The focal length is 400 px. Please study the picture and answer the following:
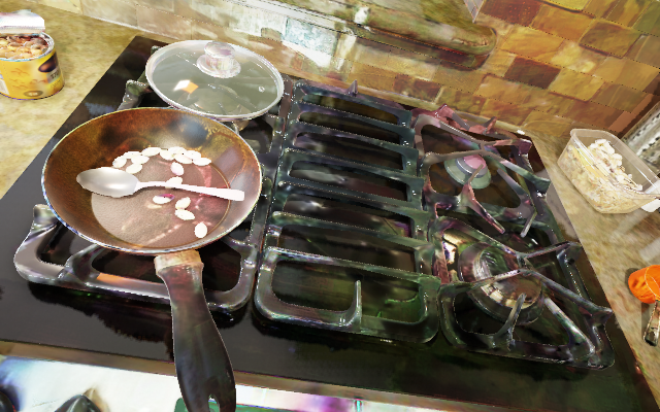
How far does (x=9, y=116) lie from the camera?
522 millimetres

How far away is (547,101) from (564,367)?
55.1cm

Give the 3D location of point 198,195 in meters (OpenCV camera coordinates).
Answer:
(-0.146, -0.012, 0.438)

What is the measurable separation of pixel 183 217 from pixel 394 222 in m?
0.293

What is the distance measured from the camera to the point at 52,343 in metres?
0.360

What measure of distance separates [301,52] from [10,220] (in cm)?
53.9

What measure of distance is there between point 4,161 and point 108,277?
234 mm

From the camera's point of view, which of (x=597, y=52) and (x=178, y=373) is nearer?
(x=178, y=373)

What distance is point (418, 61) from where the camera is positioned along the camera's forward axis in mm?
763

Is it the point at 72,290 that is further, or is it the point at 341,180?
the point at 341,180

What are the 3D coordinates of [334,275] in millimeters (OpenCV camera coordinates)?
(6, 86, 486)

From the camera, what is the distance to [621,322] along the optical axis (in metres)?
0.558

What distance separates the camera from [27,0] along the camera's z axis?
706 millimetres

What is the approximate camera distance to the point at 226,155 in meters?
0.469

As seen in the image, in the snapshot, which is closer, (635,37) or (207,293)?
(207,293)

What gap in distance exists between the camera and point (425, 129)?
75.1cm

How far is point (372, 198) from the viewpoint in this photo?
551 millimetres
